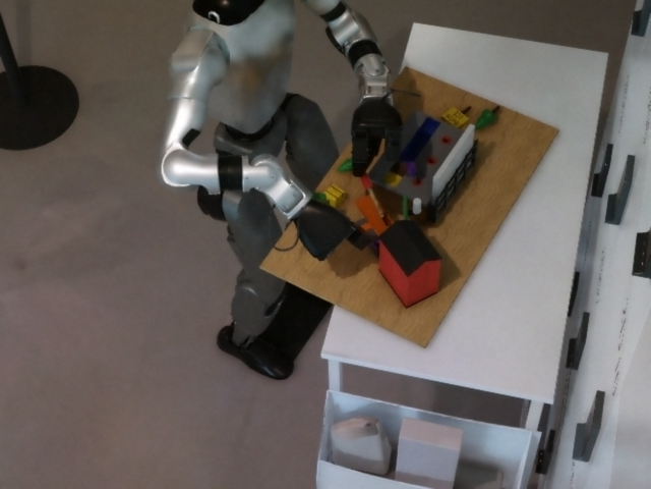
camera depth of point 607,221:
1.83 meters
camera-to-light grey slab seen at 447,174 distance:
2.24 meters
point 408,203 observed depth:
2.27 meters
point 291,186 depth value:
2.07 meters
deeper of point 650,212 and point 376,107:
point 376,107
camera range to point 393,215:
2.31 meters
